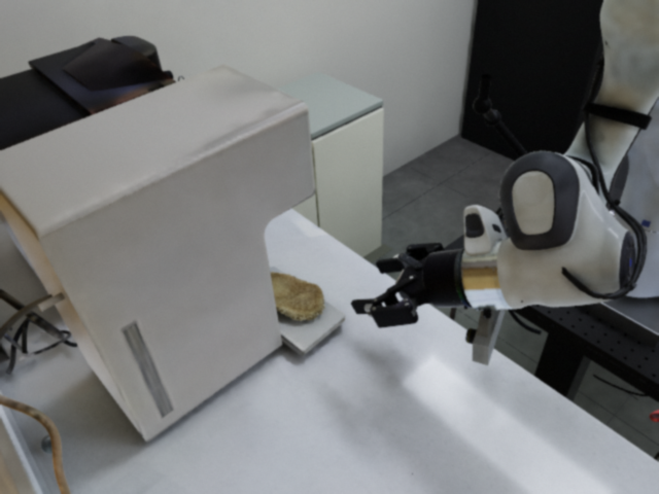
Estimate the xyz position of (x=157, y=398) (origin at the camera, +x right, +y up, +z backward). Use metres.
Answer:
(-0.224, -0.197, -0.708)

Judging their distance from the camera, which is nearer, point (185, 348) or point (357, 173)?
point (185, 348)

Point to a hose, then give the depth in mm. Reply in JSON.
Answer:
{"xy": [57, 454], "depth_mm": 562}

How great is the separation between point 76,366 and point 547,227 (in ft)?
2.346

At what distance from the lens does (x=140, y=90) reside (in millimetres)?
841

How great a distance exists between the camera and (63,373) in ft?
2.777

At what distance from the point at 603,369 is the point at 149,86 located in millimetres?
1664

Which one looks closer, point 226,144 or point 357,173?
point 226,144

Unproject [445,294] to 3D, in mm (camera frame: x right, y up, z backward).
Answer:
(145, -60, -685)

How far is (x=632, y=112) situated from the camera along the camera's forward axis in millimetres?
638

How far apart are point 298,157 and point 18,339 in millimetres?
567

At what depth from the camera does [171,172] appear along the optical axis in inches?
22.18

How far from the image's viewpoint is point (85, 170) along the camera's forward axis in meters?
0.565

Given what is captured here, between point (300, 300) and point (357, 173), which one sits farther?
point (357, 173)

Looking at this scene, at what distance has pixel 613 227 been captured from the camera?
0.576 meters

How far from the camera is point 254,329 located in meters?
0.783

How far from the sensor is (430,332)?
87.1 centimetres

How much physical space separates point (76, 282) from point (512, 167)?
486 mm
